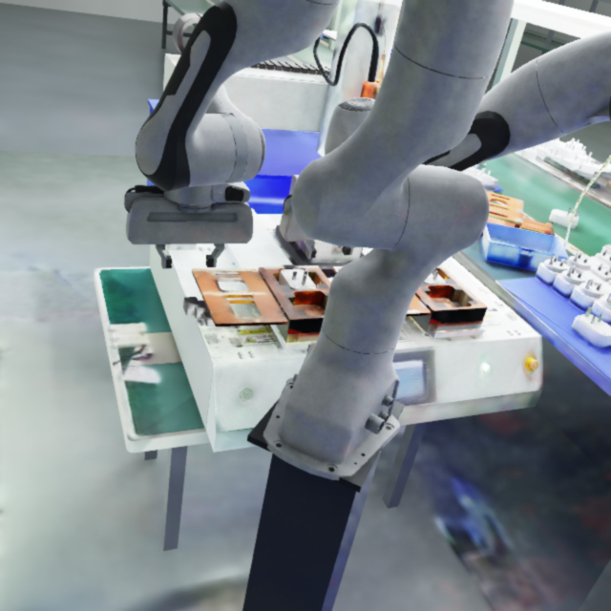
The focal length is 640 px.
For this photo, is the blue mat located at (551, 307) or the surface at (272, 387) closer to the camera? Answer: the surface at (272, 387)
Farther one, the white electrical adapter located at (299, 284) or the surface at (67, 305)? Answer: the surface at (67, 305)
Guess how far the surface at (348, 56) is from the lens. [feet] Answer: 4.0 ft
